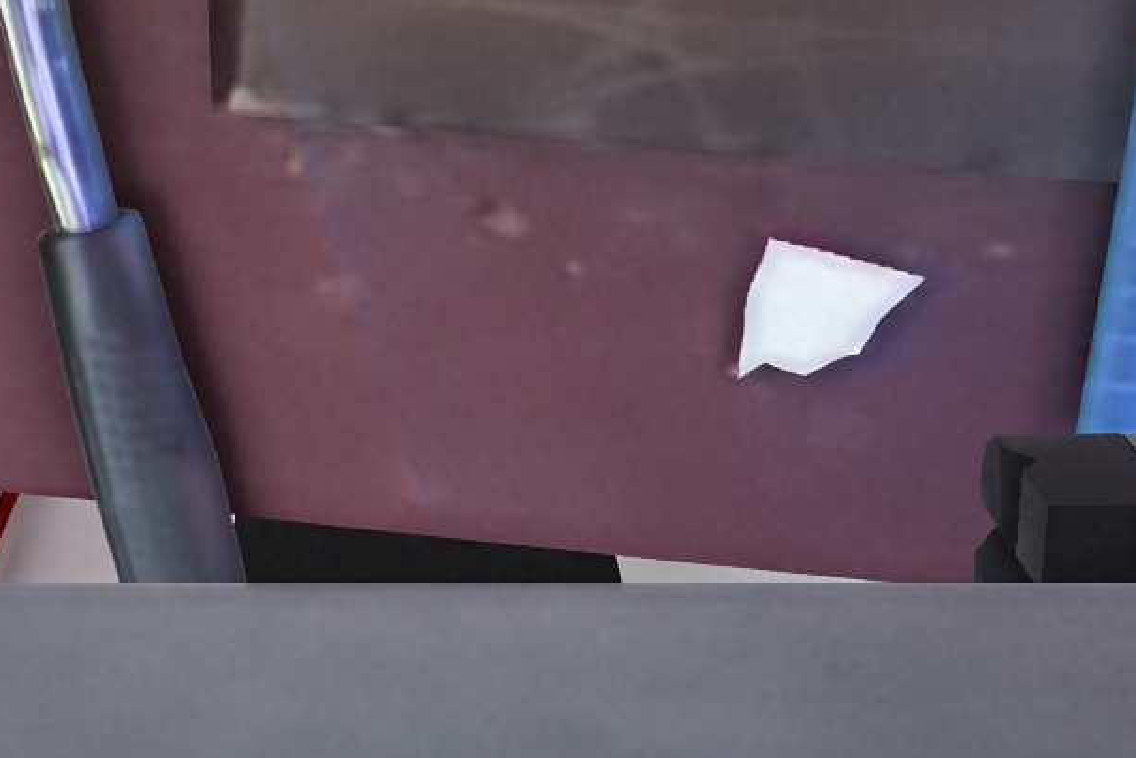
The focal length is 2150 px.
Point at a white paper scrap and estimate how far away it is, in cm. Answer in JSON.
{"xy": [819, 296], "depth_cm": 41.4}
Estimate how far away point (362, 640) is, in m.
0.107
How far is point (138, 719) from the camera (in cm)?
9.9
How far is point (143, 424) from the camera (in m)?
0.404
